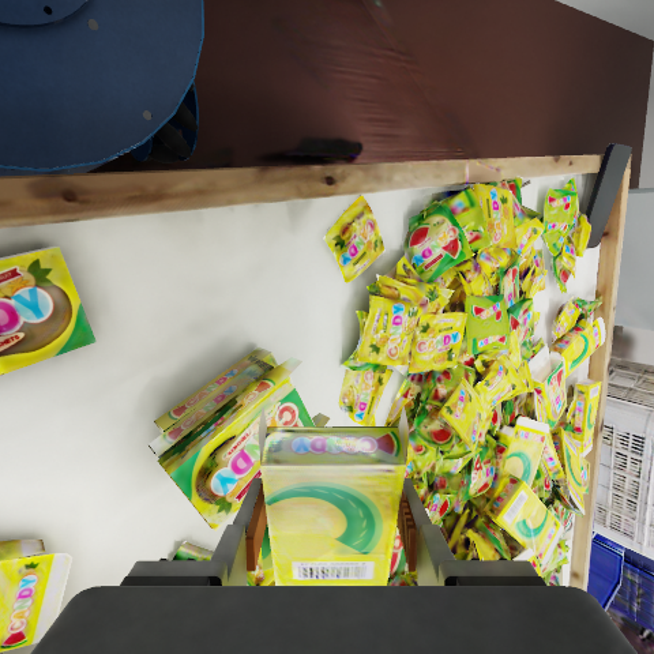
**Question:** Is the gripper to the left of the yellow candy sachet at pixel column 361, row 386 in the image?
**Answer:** yes

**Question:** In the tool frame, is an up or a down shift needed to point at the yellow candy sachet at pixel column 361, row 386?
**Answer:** down

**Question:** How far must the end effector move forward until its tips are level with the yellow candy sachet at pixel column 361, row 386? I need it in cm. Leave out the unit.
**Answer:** 22.1

